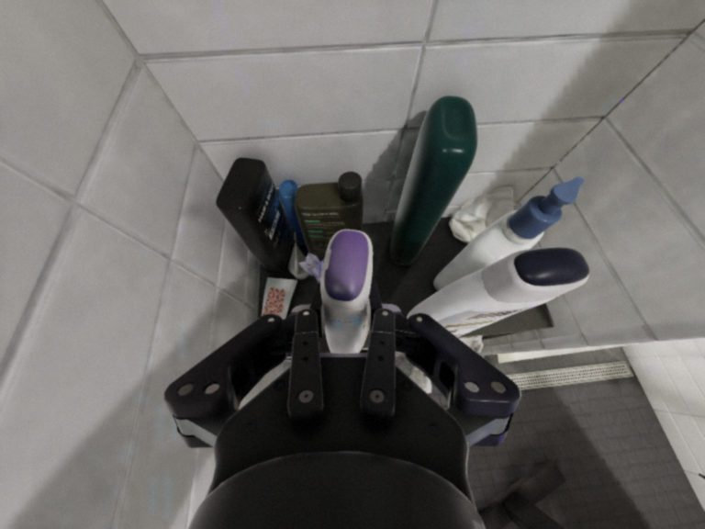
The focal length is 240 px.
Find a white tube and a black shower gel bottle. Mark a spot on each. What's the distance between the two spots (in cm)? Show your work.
White tube: at (272, 303), depth ≈ 34.0 cm
Black shower gel bottle: at (274, 241), depth ≈ 31.5 cm
Difference in the image plane ≈ 8.7 cm
Depth difference = 34.0 − 31.5 = 2.5 cm
Straight-line distance = √(difference in the image plane² + depth difference²) = √(8.7² + 2.5²) = 9.1 cm
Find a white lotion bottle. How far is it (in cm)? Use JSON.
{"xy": [341, 268], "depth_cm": 13.1}
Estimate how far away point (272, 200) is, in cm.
28.5
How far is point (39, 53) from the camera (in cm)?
11.7
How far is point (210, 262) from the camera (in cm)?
25.5
